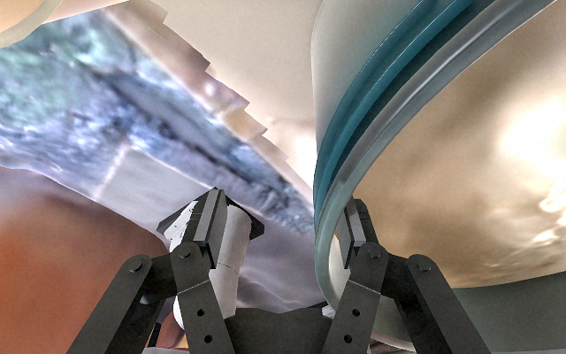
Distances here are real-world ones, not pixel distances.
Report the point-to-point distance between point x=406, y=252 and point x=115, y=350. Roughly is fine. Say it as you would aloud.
Twenty-one centimetres
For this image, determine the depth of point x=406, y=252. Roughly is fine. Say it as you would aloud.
Twenty-three centimetres
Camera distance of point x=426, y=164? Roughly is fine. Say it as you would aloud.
Seventeen centimetres
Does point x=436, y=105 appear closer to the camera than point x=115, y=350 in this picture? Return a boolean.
False
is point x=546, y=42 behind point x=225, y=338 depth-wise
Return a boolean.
True
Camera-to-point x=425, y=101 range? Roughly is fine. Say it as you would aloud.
Nine centimetres
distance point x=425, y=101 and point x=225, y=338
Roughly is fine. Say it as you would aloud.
Ten centimetres
